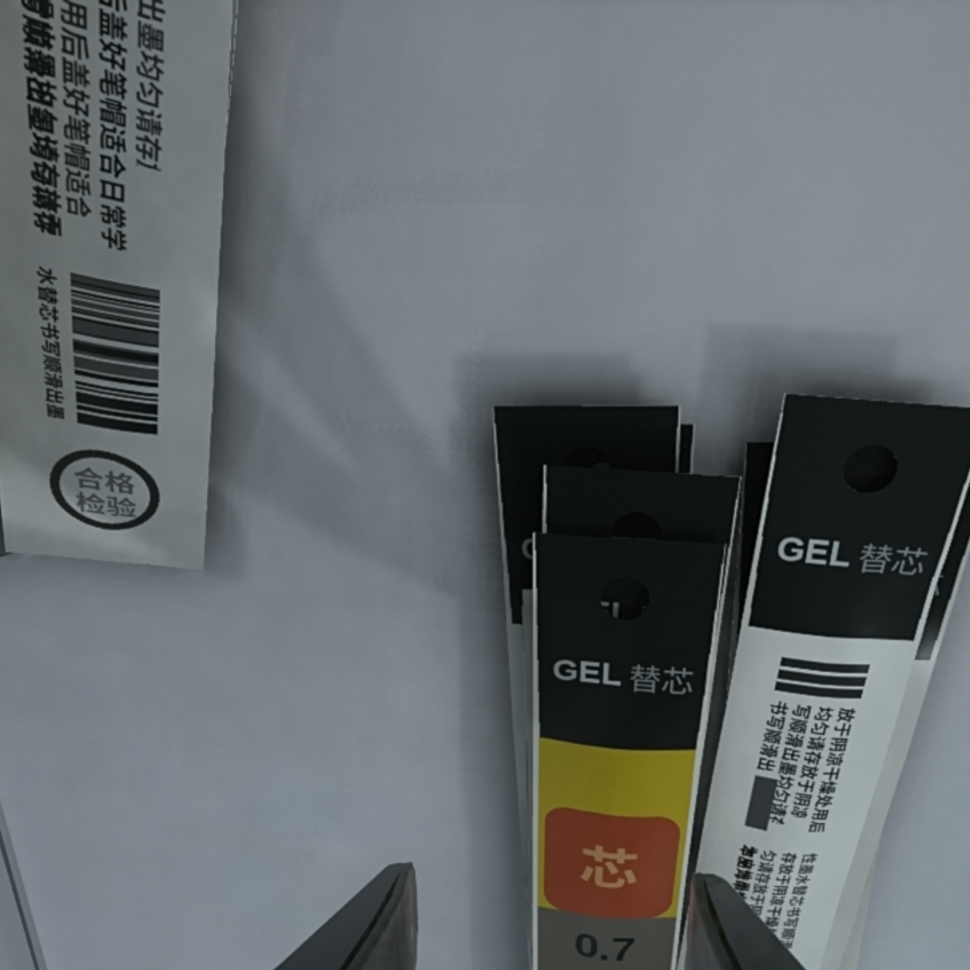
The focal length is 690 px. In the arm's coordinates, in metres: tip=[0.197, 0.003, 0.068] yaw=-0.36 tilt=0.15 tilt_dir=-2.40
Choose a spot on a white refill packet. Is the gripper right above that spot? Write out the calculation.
White refill packet: pixel (831, 656)
Spot straight below the gripper: (563, 775)
Error right in the picture ≈ 0.039 m
Error up in the picture ≈ 0.022 m
Picture right, in the arm's axes = (cos(yaw), sin(yaw)) = (cos(-0.36), sin(-0.36)) = (0.936, -0.352)
Picture up, in the arm's axes = (-sin(yaw), cos(yaw)) = (0.352, 0.936)
Move = error right · picture right + error up · picture up = 0.039 · (0.936, -0.352) + 0.022 · (0.352, 0.936) = (0.044, 0.007) m
Target = tip + move = (0.197, 0.003) + (0.044, 0.007) = (0.241, 0.010) m
Length of the move = √(0.044² + 0.007²) = 0.045 m
Lined up (within 0.02 m)? 0.045 ≥ 0.02, so no
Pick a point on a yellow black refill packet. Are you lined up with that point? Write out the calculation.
Yellow black refill packet: pixel (632, 706)
Spot straight below the gripper: (563, 775)
Error right in the picture ≈ 0.010 m
Error up in the picture ≈ 0.014 m
Picture right, in the arm's axes = (cos(yaw), sin(yaw)) = (cos(-0.36), sin(-0.36)) = (0.936, -0.352)
Picture up, in the arm's axes = (-sin(yaw), cos(yaw)) = (0.352, 0.936)
Move = error right · picture right + error up · picture up = 0.010 · (0.936, -0.352) + 0.014 · (0.352, 0.936) = (0.014, 0.010) m
Target = tip + move = (0.197, 0.003) + (0.014, 0.010) = (0.211, 0.013) m
Length of the move = √(0.014² + 0.010²) = 0.017 m
Lined up (within 0.02 m)? 0.017 < 0.02, so yes
